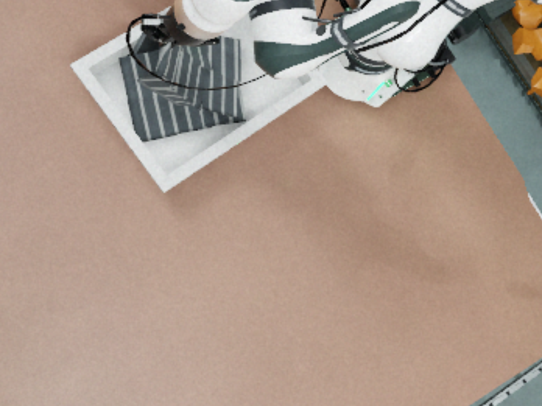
Depth to the spot at pixel 134,203, please. (Unit: m) -> 1.79 m.
Depth to the spot at pixel 87,120, please. (Unit: m) -> 1.81 m.
Depth to the spot at pixel 382,123, please. (Unit: m) -> 1.91 m.
Depth to the spot at pixel 475,189, please. (Unit: m) -> 1.91 m.
Depth to the spot at pixel 268,154, please. (Unit: m) -> 1.85 m.
